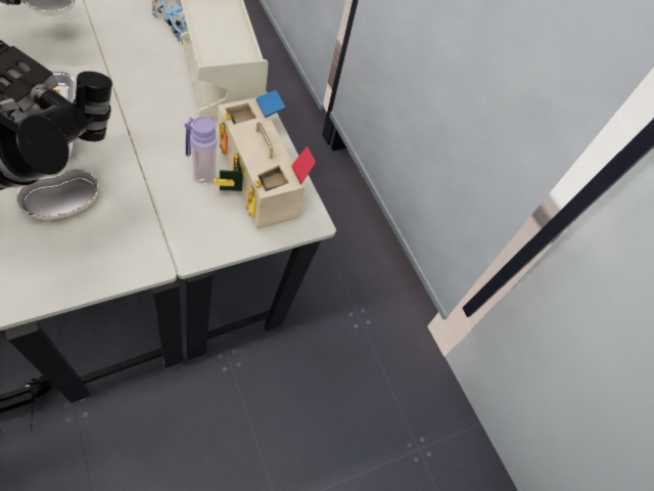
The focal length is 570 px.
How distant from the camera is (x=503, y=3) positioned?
1.28m

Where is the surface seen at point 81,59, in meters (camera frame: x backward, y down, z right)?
(-1.573, -0.511, -0.676)

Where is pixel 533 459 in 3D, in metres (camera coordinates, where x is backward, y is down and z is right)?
(-1.745, 0.654, 0.632)

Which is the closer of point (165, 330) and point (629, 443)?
point (629, 443)

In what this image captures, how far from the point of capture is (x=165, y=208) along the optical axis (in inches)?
53.94

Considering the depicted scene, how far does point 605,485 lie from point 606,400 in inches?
10.30

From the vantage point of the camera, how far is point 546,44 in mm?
1199

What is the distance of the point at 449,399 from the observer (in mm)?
2004

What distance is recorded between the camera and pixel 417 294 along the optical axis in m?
2.20

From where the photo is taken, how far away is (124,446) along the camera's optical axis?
69.06 inches

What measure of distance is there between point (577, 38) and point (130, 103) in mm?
1092

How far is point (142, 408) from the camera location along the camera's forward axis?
5.973 ft

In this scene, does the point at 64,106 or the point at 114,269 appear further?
the point at 114,269

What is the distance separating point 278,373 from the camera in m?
1.95

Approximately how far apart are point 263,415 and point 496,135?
1134mm

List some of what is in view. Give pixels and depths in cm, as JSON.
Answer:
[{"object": "wooden latch box", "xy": [248, 126], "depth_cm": 137.9}, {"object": "kidney dish", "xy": [32, 198], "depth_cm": 132.4}, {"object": "clear purple water bottle", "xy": [204, 160], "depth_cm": 134.1}]

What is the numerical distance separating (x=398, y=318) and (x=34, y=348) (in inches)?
49.68

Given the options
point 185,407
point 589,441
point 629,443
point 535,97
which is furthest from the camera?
point 185,407
